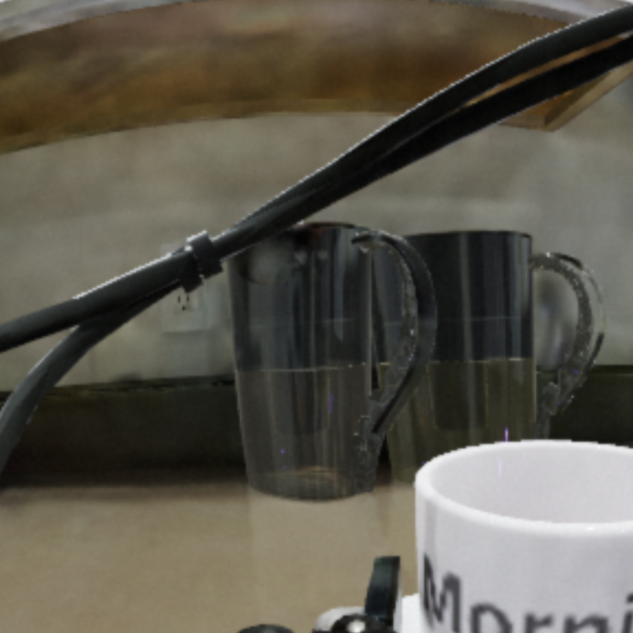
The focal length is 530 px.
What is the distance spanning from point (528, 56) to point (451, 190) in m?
0.605

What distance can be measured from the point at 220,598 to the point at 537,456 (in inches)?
9.09

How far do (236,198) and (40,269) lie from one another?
0.283 meters

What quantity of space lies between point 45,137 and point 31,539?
1.686ft

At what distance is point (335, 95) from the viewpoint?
0.641 meters

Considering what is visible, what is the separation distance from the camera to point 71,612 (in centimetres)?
28.3

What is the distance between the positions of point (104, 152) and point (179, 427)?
0.377 metres

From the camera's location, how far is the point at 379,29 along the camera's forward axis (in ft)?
1.566

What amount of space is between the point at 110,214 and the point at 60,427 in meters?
0.277

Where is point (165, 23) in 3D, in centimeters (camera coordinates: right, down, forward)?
(-15.5, -28.1, 45.4)

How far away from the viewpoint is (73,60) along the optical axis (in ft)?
1.627

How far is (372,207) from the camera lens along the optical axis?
0.663 meters

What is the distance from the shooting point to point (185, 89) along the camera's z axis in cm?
60.5

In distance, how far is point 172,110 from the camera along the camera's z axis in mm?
655

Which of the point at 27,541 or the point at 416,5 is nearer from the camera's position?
the point at 27,541

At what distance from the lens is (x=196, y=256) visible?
10.0cm

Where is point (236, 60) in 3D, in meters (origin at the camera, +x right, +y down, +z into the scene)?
(-0.099, -0.280, 0.543)

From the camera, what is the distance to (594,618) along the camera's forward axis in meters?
0.088

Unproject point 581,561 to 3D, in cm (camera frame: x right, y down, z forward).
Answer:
(5.2, 4.9, 8.9)
